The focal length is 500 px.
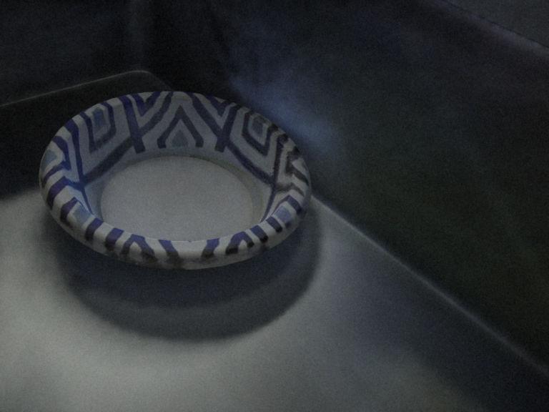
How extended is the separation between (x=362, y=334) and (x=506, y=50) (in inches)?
6.01

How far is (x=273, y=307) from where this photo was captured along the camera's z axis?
10.44 inches

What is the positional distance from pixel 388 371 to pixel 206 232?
0.416 feet

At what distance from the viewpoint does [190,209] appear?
306mm

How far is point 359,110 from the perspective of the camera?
0.284 metres

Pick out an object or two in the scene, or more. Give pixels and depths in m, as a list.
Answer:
- patterned plate [178,207]: 0.306 m

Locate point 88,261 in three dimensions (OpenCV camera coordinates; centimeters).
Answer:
(-10.0, 3.0, 26.6)

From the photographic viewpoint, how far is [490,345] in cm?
27.1

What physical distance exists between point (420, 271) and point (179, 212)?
15.0cm

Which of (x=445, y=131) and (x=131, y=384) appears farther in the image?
(x=445, y=131)

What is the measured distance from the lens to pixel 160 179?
32.1 centimetres

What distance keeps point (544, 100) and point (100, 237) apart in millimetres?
207

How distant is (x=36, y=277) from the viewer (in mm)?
254

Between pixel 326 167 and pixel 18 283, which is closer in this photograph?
pixel 18 283

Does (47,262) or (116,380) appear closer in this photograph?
(116,380)

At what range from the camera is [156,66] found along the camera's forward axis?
1.353 feet

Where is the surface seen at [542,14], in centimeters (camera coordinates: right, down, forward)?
(10.7, -7.6, 19.9)

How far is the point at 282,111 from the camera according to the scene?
0.328m
